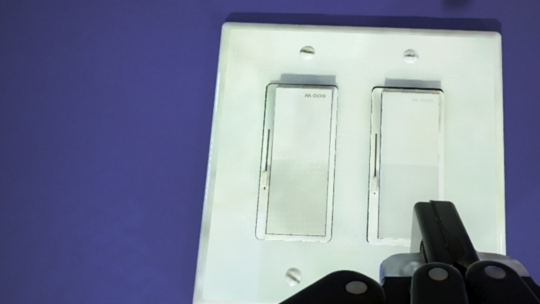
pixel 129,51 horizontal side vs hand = left
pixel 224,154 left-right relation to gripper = left
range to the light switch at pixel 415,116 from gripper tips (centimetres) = 7.5
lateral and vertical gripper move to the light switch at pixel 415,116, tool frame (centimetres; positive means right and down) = (0.4, -1.7)
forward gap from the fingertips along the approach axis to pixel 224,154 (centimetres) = 6.8
